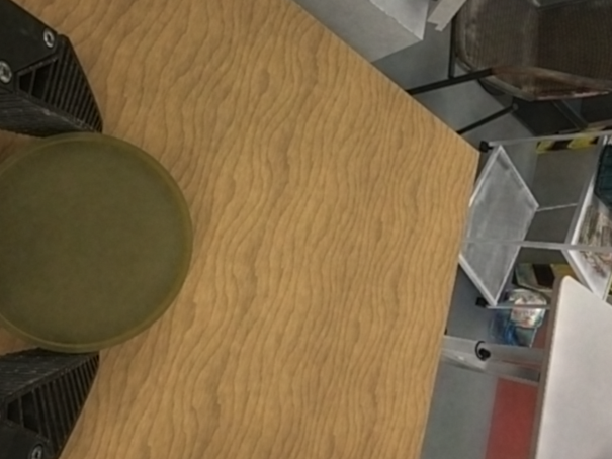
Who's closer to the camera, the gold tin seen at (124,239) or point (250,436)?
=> The gold tin seen at (124,239)
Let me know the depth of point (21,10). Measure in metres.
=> 0.122m
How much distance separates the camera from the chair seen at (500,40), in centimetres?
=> 140.3cm
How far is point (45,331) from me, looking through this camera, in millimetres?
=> 154mm
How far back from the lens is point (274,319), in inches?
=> 10.0in
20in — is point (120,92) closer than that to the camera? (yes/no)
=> Yes
